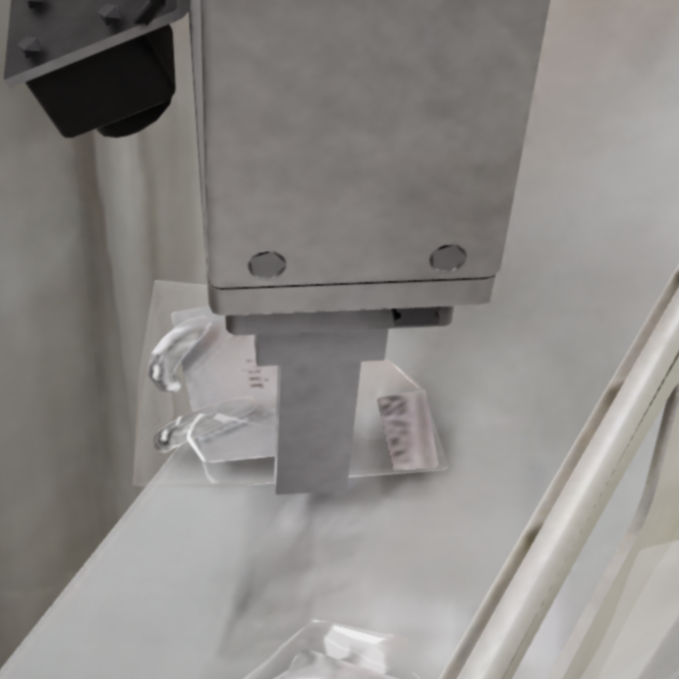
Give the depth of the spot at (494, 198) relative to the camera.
19.5 cm.
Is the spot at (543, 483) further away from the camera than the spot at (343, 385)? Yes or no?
Yes.
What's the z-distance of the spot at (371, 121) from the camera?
18.3 cm.
